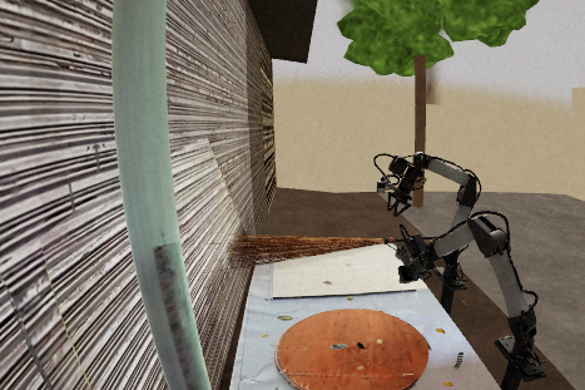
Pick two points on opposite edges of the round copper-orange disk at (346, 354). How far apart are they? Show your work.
Real span ≈ 46.6 cm
Endpoints: (277, 354), (428, 354)
Apparent span = 428 − 277 = 151 px
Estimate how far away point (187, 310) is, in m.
0.58
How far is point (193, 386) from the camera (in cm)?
61.3
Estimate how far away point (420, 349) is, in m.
1.03
